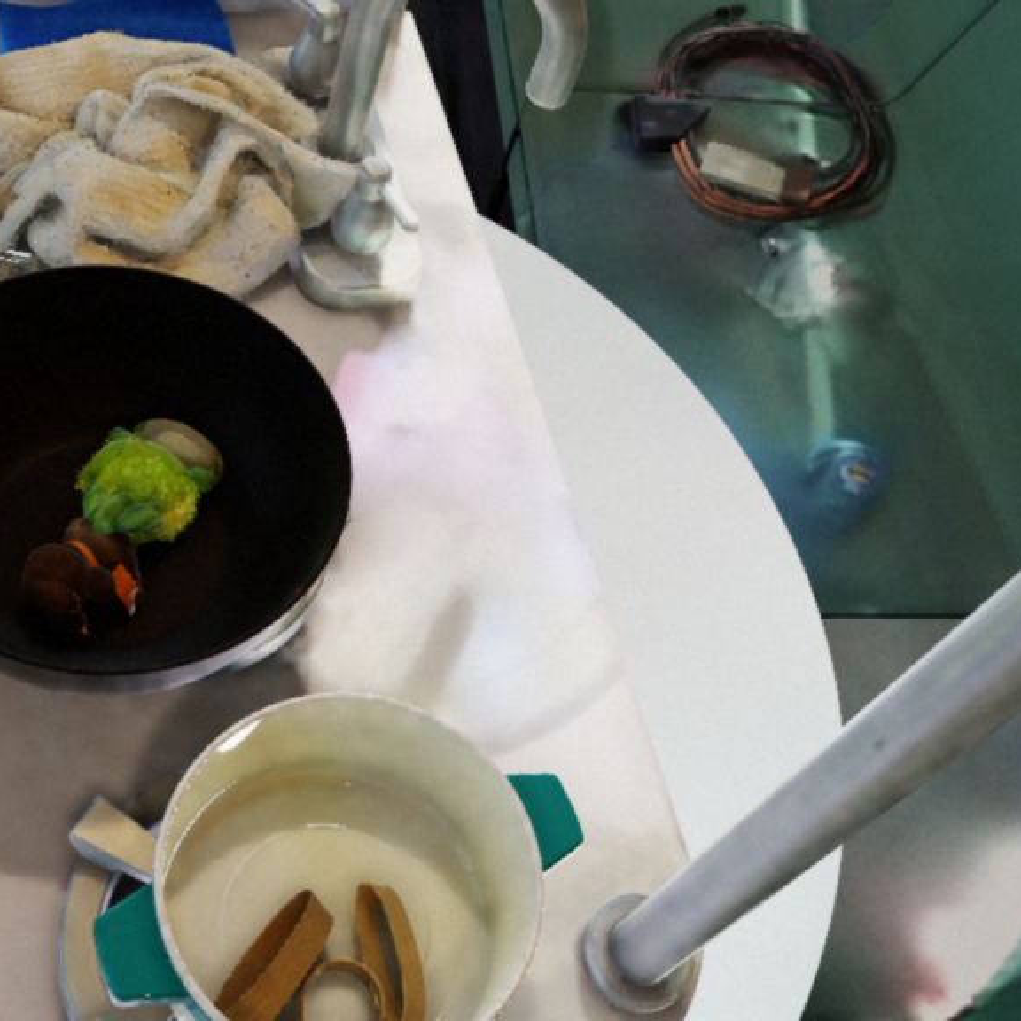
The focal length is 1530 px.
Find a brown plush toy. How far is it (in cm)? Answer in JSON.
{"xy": [55, 569], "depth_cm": 54.7}
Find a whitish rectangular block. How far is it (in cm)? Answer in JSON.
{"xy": [720, 163], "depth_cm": 189.0}
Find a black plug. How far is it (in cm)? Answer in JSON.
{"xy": [670, 117], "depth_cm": 192.8}
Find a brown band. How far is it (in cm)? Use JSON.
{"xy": [257, 986], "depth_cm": 48.7}
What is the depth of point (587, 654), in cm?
64.0
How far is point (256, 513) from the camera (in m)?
0.602
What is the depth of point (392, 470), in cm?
66.8
